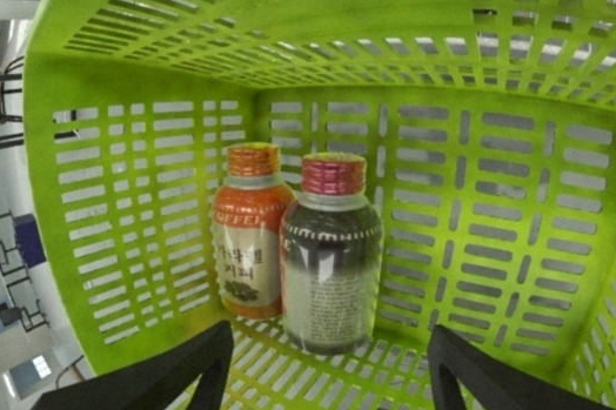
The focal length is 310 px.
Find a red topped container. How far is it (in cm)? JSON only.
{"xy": [335, 234], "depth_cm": 16.1}
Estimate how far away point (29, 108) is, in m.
0.110
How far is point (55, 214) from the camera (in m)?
0.133
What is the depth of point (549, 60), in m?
0.370
